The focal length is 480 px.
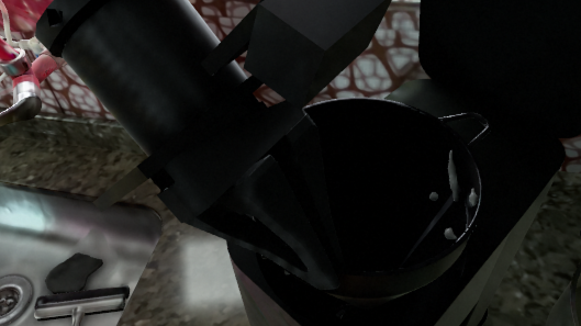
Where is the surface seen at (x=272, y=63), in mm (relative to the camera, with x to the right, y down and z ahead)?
(-5, -28, 138)

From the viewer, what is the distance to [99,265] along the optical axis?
0.810 meters

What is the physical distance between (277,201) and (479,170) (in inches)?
5.16

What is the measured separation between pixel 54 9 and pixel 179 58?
0.161 feet

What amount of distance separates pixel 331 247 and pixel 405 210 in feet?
0.383

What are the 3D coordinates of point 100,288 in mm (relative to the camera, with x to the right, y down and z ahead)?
(-311, 205, 790)

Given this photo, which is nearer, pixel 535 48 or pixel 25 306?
pixel 535 48

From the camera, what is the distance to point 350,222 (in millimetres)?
358

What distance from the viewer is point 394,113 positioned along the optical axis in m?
0.313

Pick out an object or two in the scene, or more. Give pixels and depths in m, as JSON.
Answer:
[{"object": "silver tap lever", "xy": [26, 105], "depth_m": 0.540}, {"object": "red tap", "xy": [26, 74], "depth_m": 0.579}, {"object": "steel sink squeegee", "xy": [74, 308], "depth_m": 0.749}]

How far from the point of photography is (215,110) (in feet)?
0.610

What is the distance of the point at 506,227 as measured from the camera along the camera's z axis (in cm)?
31.1

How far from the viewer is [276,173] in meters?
0.192

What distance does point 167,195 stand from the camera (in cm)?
17.8

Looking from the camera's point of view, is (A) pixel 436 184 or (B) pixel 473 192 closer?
(B) pixel 473 192

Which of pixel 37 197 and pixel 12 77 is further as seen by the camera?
pixel 37 197

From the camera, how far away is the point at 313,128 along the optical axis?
0.695 feet

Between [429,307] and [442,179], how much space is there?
0.330ft
